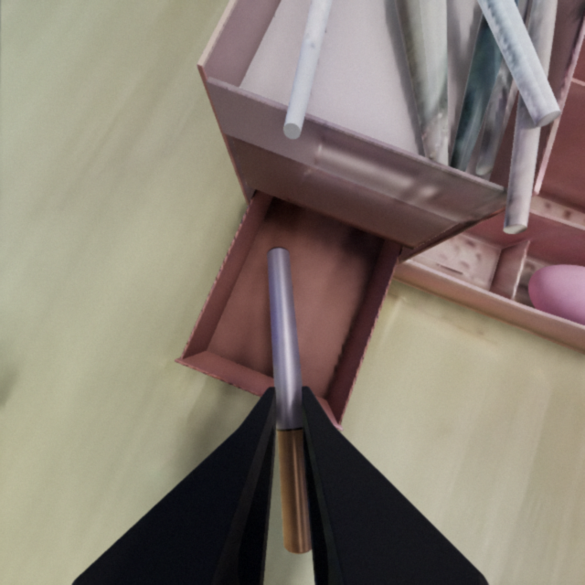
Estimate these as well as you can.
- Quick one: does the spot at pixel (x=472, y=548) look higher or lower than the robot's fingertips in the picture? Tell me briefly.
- The spot at pixel (x=472, y=548) is lower in the picture.
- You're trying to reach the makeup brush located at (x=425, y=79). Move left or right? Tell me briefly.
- Confirmed: right.
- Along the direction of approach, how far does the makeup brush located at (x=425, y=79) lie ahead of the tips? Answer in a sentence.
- I'd say 13 mm.
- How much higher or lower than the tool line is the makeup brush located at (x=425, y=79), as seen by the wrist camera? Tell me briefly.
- About 120 mm up.
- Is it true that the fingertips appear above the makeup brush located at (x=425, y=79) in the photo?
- No.
